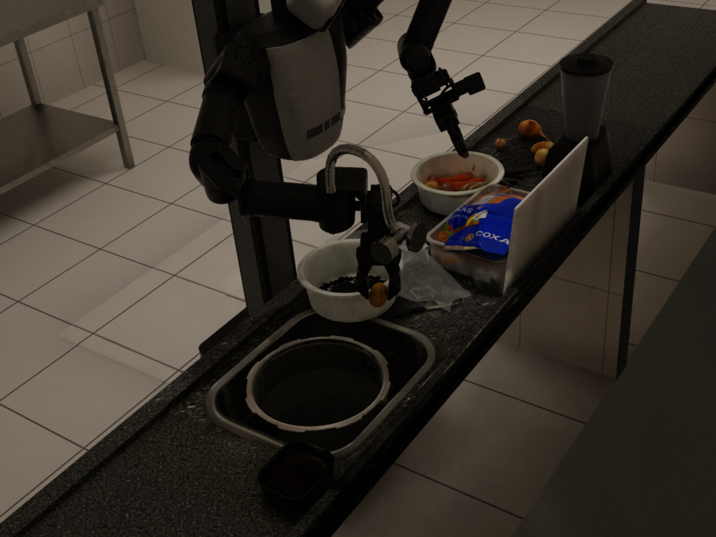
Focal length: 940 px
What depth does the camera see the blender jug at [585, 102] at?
The blender jug at [585, 102] has a depth from the camera of 247 centimeters.
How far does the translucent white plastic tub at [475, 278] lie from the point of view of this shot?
Relative to the camera, the translucent white plastic tub at [475, 278] sits at a depth of 226 centimeters.
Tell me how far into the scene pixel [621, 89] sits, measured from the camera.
The image puts pixel [621, 89] at a depth of 320 centimeters.
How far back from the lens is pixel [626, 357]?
From the viewpoint of this photo, pixel [626, 357] is 317 centimeters away.
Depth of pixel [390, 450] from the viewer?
Looking through the camera, pixel [390, 450] is about 185 centimeters away.
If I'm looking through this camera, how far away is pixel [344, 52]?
From the viewpoint of this photo, pixel [344, 52] is 234 centimeters away.
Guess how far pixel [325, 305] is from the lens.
The range from the camera to pixel [325, 305] is 218 centimeters.
